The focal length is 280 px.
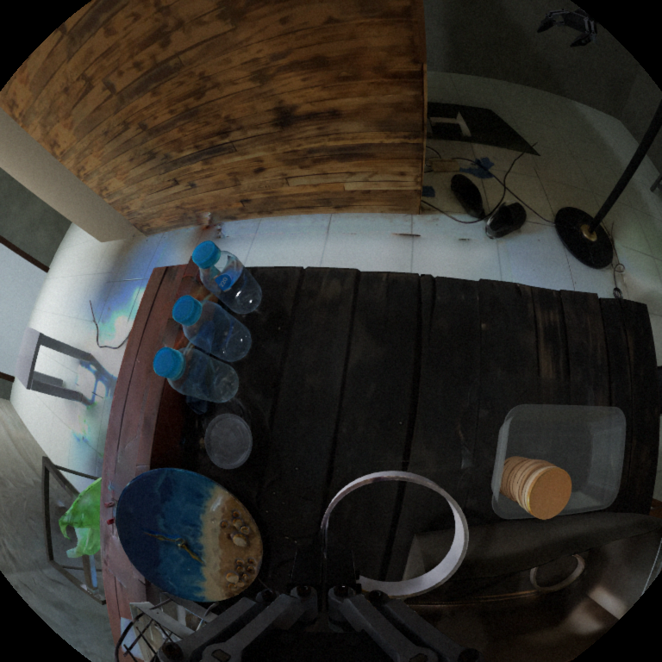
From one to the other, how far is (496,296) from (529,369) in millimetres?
104

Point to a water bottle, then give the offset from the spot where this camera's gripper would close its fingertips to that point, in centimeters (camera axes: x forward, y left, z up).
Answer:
[216,327], offset (15.0, 12.2, 12.3)

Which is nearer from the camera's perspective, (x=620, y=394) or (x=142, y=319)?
(x=620, y=394)

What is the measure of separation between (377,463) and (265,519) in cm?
15.9

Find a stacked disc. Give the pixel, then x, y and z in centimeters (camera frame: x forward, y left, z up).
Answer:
(543,494), at (16.0, -17.8, -13.7)

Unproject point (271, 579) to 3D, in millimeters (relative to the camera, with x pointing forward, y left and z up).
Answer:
(257, 76, -321)

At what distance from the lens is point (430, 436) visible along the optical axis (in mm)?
287

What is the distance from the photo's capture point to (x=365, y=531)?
0.26 metres

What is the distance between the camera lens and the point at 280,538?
0.911ft

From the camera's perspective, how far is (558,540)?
0.455 feet

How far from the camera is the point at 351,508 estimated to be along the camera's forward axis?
27.7cm

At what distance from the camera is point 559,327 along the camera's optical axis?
0.943 feet

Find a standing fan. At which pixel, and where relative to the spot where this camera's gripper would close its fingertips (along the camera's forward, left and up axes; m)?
(582,246), offset (0.843, -1.283, 0.547)

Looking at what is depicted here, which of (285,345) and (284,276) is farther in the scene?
(284,276)

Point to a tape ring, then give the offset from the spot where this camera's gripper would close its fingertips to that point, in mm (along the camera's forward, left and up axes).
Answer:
(462, 534), offset (-26, -76, 6)

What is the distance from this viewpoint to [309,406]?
32.9 cm

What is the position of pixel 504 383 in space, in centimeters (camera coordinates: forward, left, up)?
(28.6, -20.6, -6.2)

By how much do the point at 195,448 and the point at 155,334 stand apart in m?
0.20

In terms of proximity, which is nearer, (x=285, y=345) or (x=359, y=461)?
(x=359, y=461)

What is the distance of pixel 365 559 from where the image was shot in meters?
0.25

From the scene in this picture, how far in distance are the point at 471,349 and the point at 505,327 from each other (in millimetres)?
57

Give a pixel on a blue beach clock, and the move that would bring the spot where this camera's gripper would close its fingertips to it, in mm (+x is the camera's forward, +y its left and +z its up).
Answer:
[167, 533], offset (103, 200, -134)
